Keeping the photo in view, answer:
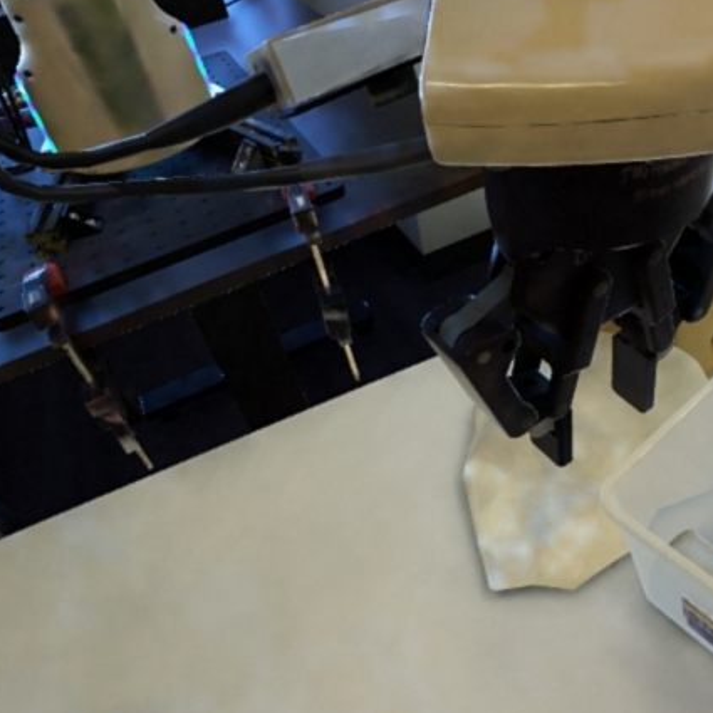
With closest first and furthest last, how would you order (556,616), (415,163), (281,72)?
(415,163)
(281,72)
(556,616)

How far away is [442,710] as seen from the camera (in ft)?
1.37

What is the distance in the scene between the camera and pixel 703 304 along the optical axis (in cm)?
27.0

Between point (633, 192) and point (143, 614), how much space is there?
0.47 m

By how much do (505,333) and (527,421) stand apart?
0.05 metres

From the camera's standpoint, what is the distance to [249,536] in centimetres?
54.2

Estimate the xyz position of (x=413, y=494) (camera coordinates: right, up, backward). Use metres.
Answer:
(0.046, -0.108, -0.534)

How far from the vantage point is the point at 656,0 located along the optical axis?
0.12 metres

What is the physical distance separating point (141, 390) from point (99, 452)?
20.8 centimetres

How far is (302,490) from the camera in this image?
56.2 cm

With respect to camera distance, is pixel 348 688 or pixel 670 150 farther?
pixel 348 688

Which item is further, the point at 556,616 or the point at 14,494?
the point at 14,494

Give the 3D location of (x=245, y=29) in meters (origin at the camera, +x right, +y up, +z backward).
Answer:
(-0.162, 0.486, -1.006)

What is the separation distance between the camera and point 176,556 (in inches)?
21.42

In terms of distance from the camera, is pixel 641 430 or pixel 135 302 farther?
pixel 135 302

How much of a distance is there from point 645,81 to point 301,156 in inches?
21.37

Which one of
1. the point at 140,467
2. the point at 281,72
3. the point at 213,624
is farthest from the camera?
the point at 140,467

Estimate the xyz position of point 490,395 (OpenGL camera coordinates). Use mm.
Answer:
(47, -13, -233)

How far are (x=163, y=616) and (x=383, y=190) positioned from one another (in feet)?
1.23

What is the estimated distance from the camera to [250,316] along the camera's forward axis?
2.233 feet

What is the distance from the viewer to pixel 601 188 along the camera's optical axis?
182 mm

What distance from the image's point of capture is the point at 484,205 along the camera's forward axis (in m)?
1.85

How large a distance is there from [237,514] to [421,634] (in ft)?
0.60
